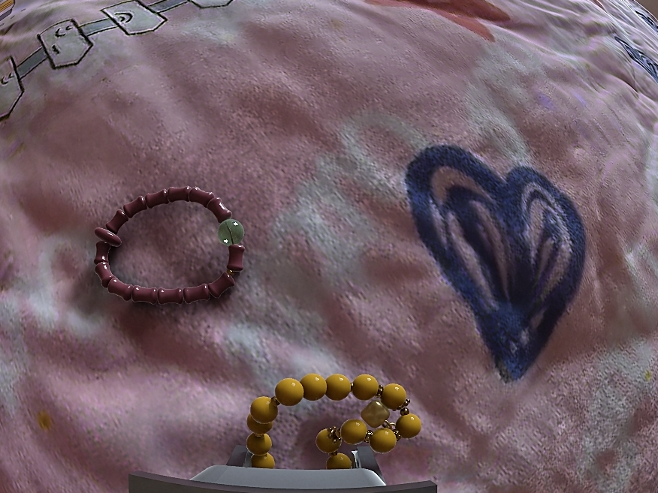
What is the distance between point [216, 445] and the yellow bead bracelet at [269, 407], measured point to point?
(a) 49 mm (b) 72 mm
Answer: (a)
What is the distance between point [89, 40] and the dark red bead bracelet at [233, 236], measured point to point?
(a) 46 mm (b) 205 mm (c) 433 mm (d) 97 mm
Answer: (b)
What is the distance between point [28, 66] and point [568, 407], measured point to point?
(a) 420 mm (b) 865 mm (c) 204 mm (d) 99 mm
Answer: (a)
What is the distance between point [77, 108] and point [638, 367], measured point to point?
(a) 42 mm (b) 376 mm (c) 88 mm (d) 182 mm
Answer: (b)
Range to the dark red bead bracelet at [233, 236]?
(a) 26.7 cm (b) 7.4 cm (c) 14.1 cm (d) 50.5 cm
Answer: (c)
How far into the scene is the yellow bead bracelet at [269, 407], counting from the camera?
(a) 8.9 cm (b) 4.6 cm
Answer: (a)
